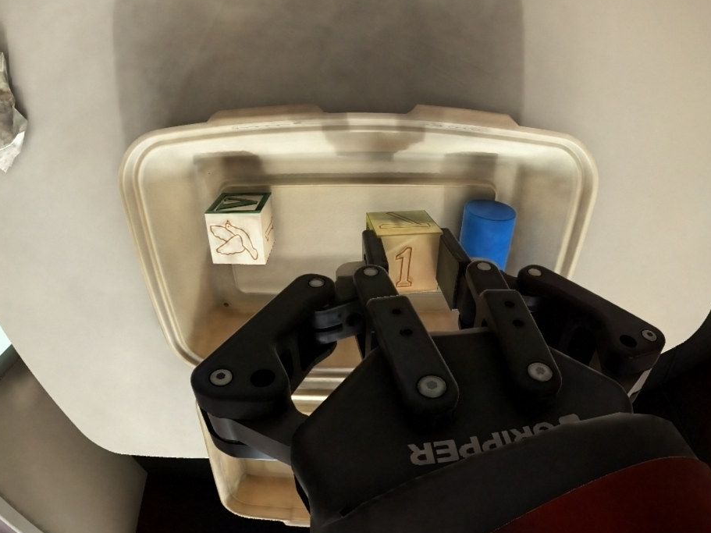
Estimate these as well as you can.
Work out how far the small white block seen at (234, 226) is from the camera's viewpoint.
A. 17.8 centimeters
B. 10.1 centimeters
A.
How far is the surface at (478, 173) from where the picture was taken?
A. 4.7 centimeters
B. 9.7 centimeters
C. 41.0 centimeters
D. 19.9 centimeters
D.
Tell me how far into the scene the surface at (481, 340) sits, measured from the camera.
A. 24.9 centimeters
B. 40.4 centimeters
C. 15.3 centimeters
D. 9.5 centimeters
D.
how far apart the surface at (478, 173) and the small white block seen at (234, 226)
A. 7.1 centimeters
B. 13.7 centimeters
B.
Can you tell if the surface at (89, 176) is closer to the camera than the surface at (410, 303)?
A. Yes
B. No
B.
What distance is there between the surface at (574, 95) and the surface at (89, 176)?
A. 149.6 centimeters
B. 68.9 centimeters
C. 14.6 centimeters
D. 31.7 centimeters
D.
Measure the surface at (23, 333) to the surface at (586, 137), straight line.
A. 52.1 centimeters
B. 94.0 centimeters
A.
